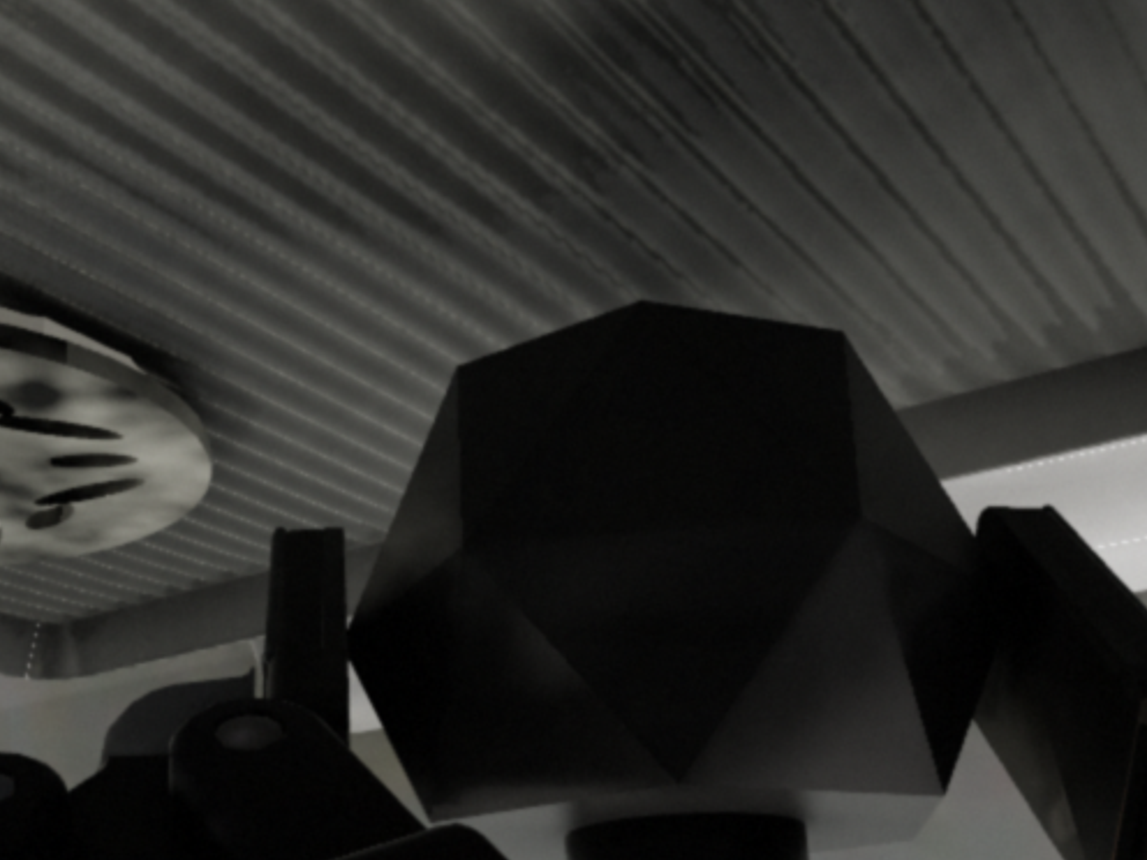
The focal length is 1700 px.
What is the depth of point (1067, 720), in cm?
14.5
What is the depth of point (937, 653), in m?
0.143
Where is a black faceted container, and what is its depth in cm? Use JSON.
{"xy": [785, 592], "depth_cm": 13.4}
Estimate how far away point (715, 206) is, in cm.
17.8
